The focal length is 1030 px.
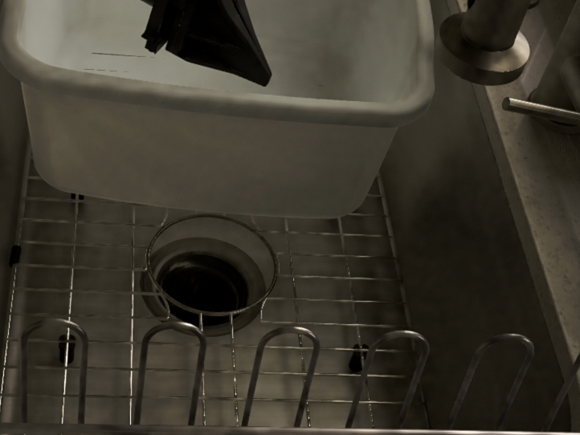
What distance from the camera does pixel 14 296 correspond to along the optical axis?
91.0cm

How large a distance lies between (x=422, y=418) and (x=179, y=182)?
301mm

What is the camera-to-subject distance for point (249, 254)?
3.294ft

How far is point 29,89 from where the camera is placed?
867mm

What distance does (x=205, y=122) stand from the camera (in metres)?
0.869

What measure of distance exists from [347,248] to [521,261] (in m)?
0.295

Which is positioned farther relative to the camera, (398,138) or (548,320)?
(398,138)

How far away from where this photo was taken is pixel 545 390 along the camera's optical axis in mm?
698

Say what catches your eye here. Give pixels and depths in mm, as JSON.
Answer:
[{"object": "metal dish rack", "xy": [394, 434], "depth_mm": 464}, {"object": "silver tap handle", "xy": [562, 113], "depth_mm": 721}, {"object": "sink bottom grid", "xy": [358, 363], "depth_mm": 918}]

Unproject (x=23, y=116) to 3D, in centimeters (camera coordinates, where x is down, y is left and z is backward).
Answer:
(-10.1, 26.8, -103.2)

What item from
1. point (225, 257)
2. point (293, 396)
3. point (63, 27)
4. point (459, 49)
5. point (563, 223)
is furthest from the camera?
point (63, 27)

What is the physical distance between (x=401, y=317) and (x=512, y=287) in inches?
8.38

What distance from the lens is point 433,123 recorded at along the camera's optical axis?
3.102 feet

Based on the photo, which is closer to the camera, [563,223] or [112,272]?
[563,223]

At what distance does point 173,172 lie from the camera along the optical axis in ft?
3.032

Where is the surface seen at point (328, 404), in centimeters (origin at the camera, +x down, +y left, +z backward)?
(16.4, -3.3, -90.1)

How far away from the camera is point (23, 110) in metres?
1.032
